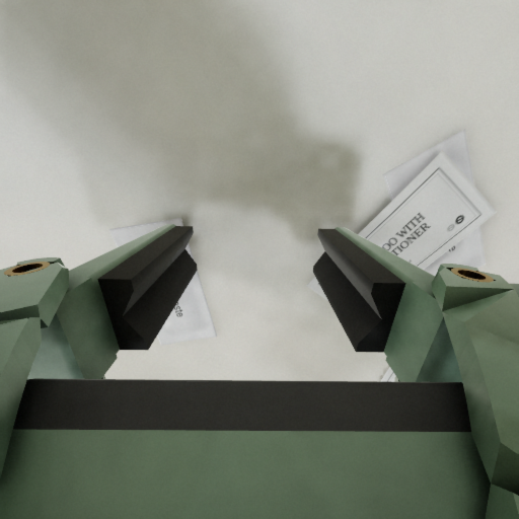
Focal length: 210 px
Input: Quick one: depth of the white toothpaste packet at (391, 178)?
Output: Approximately 0.109 metres
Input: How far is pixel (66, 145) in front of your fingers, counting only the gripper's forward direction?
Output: Approximately 0.014 metres
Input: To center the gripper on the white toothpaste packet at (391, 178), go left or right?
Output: Right
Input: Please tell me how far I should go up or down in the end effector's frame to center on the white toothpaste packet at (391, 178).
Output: 0.030 metres up
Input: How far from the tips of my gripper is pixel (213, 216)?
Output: Approximately 0.030 metres
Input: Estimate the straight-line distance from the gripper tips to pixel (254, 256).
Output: Approximately 0.022 metres
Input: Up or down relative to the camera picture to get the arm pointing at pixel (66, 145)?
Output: Up
